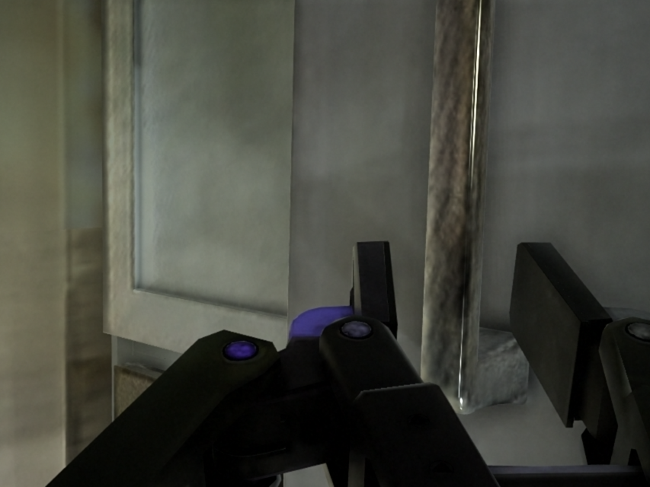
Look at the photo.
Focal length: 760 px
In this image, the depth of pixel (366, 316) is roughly 13.4 centimeters.
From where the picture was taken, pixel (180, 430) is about 10.0 centimeters away.
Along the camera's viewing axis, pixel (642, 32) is 17.8 centimeters out.
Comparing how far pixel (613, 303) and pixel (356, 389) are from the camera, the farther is pixel (613, 303).
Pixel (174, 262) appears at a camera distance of 81.4 centimeters.
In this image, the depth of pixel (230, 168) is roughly 75.0 centimeters.
